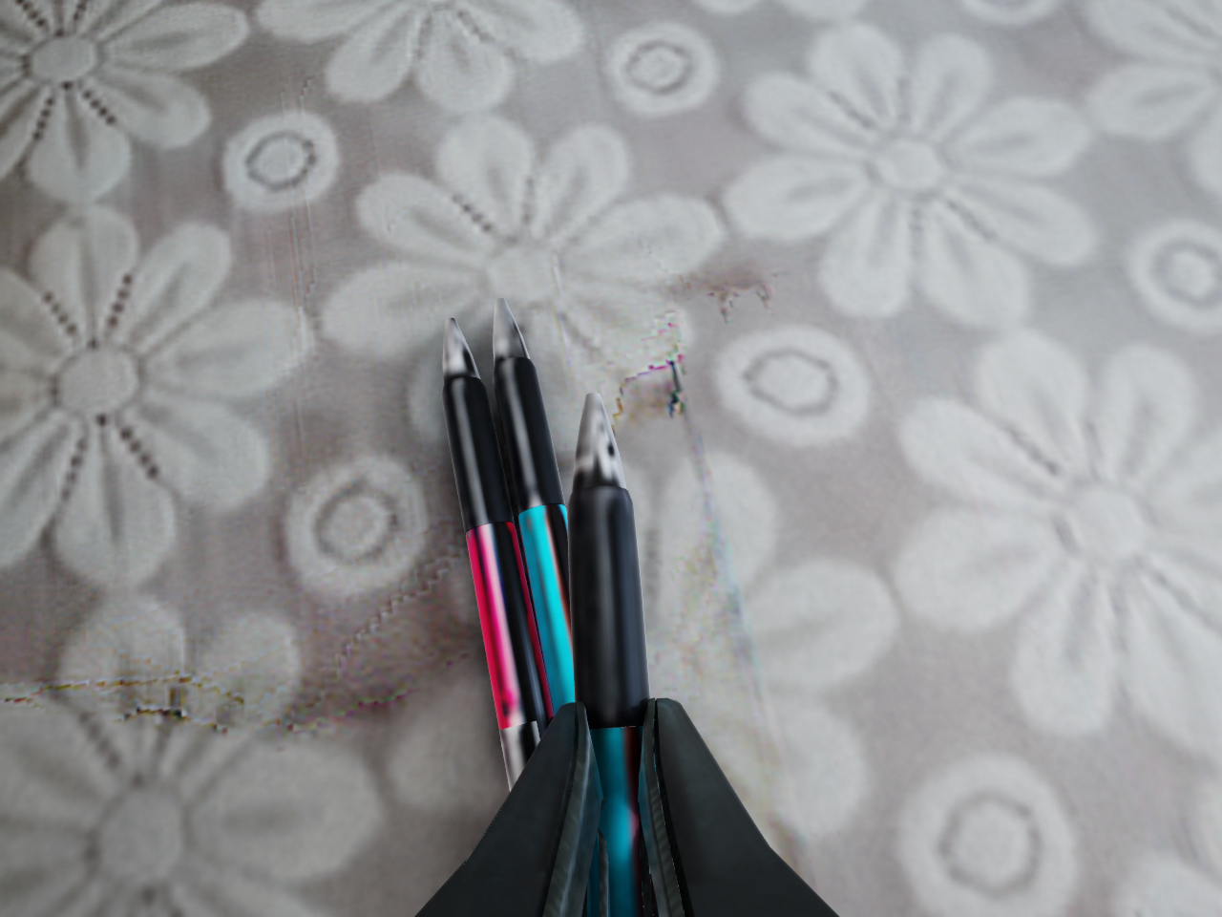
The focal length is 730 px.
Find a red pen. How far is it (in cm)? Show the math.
Location: (517, 681)
Edges: (487, 659), (541, 650)
Size in pixels = sqrt((541 - 487)^2 + (659 - 650)^2) = 55 px
Physical size: about 1.0 cm
Distance = focal length * physical size / size in pixels = 730 * 1.0 / 55 = 13.3 cm
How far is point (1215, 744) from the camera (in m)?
0.14
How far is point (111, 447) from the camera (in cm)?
16.0
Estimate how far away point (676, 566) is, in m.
0.15
